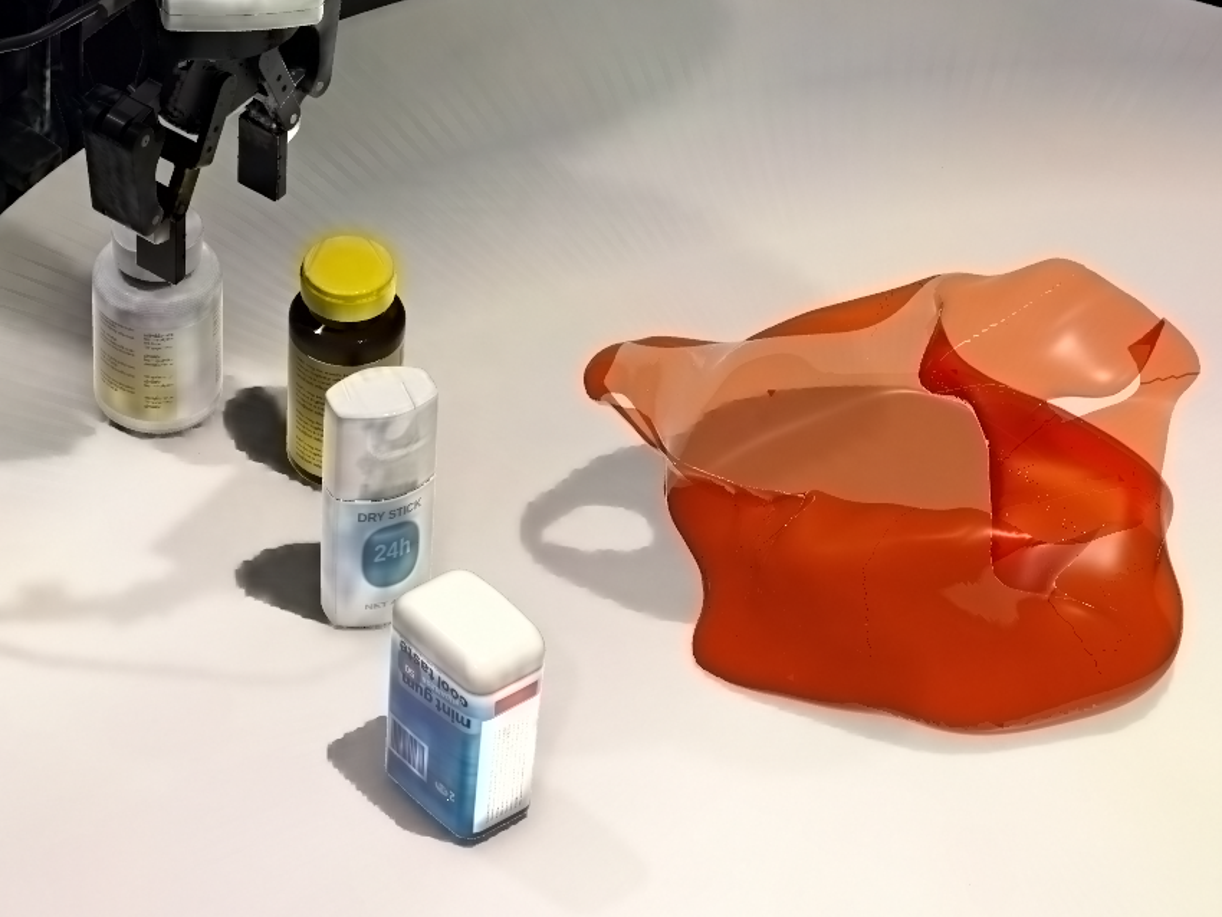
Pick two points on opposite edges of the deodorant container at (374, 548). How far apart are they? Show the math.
Actual span ≈ 4.8 cm
Edges: (320, 550), (432, 550)
Apparent span = 432 - 320 = 112 px
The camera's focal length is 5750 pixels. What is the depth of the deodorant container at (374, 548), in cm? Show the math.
Distance = focal length × actual span / apparent span = 5750 × 4.8 / 112 = 246.4 cm
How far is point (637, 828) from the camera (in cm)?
231.7
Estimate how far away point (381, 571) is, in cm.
238.0
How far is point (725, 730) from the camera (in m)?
2.359
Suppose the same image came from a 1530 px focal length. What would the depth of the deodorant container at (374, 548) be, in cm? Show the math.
Distance = focal length × actual span / apparent span = 1530 × 4.8 / 112 = 65.6 cm
